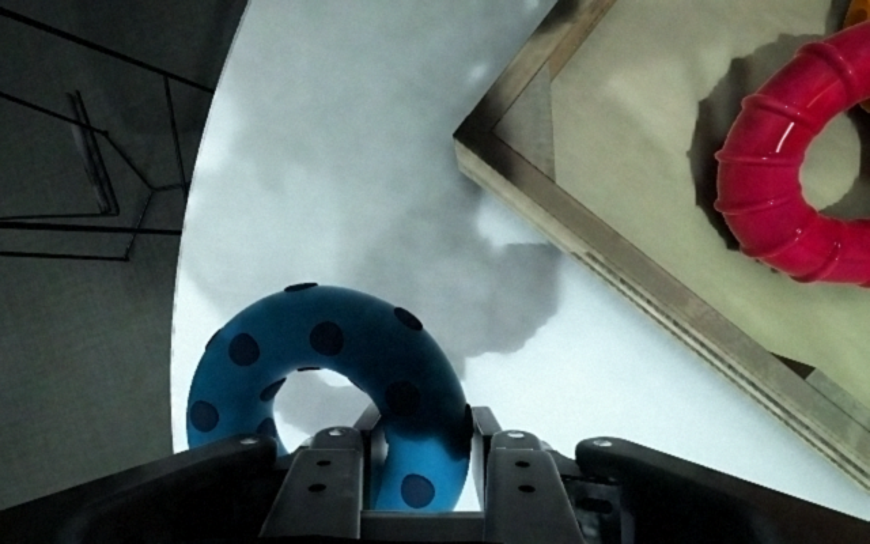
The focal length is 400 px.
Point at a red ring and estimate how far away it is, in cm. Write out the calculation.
Pixel: (757, 197)
Edge pixels: (791, 59), (791, 278)
Span in the image = 278 − 59 = 219 px
True span ≈ 8.0 cm
Depth = focal length × true span / span in the image = 400 × 8.0 / 219 = 14.6 cm
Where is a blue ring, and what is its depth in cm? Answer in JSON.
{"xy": [437, 410], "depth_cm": 11.3}
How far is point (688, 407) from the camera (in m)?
0.18
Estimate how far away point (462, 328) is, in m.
0.19
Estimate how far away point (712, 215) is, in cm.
17.5
